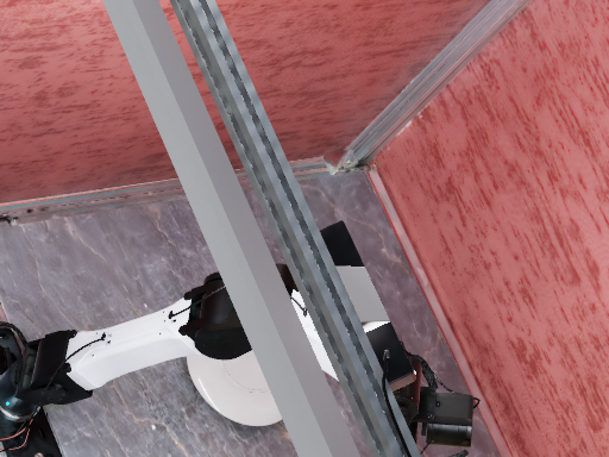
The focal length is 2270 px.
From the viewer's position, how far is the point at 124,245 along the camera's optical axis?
10.592 feet

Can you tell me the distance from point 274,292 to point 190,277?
1.14 metres

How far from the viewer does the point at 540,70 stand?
3.25m

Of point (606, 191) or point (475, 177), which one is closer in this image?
point (606, 191)

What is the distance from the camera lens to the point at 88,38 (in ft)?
9.37

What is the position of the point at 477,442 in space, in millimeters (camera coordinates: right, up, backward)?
(257, -317, -3372)

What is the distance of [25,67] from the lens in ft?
9.38

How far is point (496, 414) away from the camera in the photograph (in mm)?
3433

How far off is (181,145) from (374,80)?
119.5 centimetres

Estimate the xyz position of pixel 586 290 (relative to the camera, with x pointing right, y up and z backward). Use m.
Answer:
(0.402, -0.089, -3.231)

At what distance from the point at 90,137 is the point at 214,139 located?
968 millimetres

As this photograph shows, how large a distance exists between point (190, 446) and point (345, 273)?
103.7 cm

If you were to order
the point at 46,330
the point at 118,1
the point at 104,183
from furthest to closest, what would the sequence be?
1. the point at 104,183
2. the point at 46,330
3. the point at 118,1

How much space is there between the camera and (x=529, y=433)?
3377 millimetres

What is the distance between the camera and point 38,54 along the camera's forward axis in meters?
2.84

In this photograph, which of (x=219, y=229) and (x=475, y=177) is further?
(x=475, y=177)

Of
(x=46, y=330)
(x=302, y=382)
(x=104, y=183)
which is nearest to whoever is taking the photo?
(x=302, y=382)

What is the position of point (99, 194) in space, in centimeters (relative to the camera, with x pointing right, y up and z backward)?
(-30.0, 5.0, -332.0)

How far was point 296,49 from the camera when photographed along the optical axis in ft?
10.31

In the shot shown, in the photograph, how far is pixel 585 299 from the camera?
3236mm

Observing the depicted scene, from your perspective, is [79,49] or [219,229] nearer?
[219,229]

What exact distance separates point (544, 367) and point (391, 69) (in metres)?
0.49

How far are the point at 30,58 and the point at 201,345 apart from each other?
0.42 m
